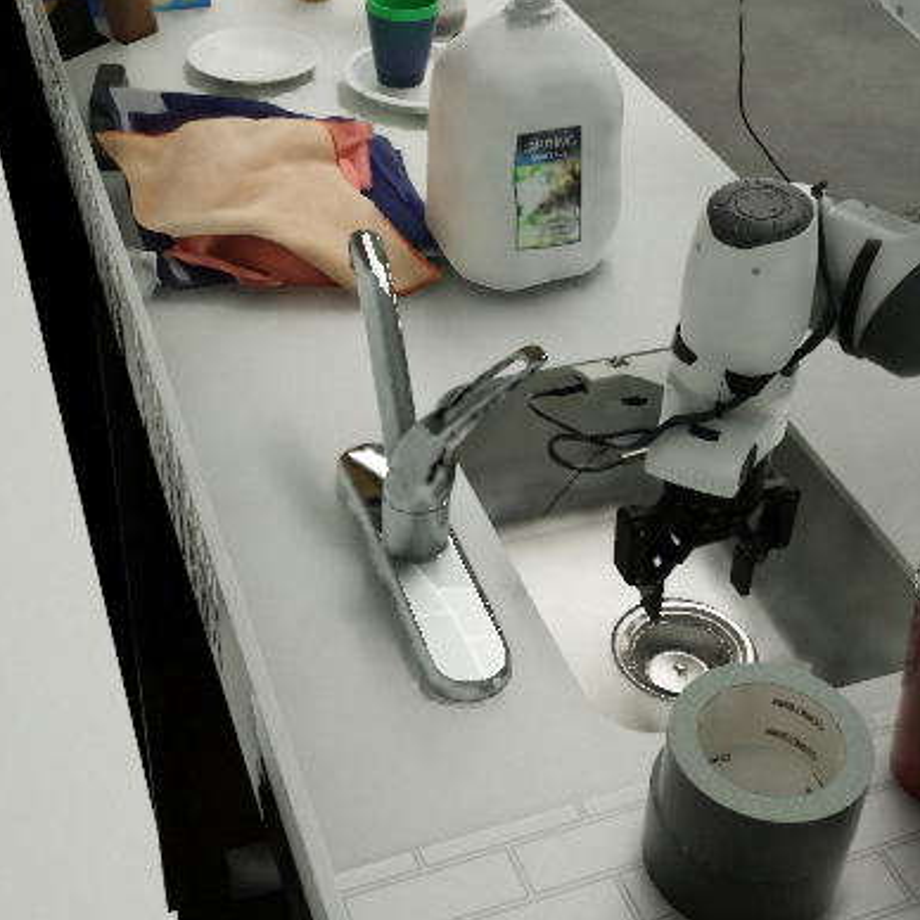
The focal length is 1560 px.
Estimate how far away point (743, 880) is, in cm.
80.9
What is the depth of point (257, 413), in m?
1.20
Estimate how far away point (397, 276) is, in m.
1.35
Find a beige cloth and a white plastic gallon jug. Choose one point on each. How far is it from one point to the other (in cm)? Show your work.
Beige cloth: at (183, 188), depth ~ 134.7 cm
White plastic gallon jug: at (539, 115), depth ~ 126.3 cm
Gap in the image plane ~ 31.0 cm
Depth gap = 134.7 - 126.3 = 8.4 cm
Total distance = sqrt(gap in the image plane**2 + depth gap**2) = sqrt(31.0**2 + 8.4**2) = 32.1 cm
